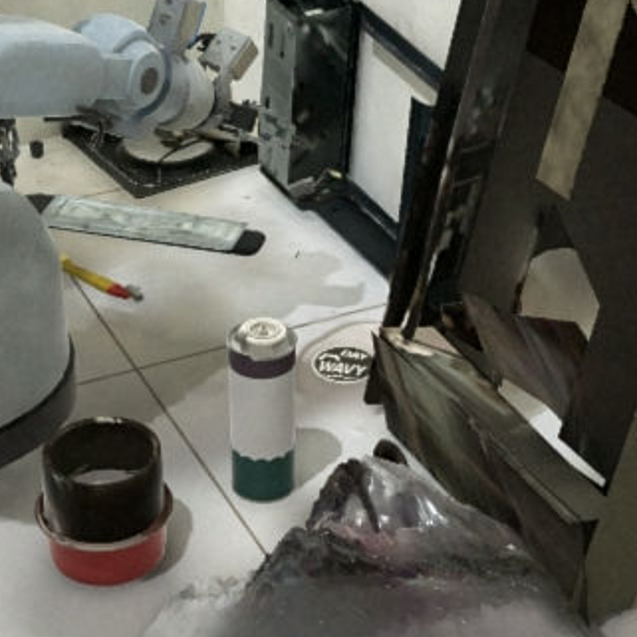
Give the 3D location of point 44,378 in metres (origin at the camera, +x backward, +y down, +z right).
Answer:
(-1.609, 0.059, -0.270)

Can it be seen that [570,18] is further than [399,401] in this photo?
No

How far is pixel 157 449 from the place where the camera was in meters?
1.525

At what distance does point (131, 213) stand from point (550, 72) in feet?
2.346

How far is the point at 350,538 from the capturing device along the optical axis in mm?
1497

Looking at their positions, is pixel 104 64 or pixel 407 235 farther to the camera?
pixel 407 235

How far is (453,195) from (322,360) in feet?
0.923

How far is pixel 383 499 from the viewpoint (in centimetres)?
153.8

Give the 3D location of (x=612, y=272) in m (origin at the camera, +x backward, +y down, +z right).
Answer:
(-1.531, -0.042, 0.273)

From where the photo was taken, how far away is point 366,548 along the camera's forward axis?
1.490 m

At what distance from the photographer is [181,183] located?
220.4 cm

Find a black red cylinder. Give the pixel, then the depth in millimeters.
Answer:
[86, 526], 1497 millimeters

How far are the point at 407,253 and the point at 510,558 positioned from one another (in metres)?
0.351

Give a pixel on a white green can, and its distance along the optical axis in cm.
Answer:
(274, 453), 161.4 cm

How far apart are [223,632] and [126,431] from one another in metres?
0.251

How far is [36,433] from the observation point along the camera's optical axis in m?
1.615

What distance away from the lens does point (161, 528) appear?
5.076ft

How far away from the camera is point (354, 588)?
1.437 metres

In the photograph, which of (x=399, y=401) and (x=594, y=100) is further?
(x=399, y=401)
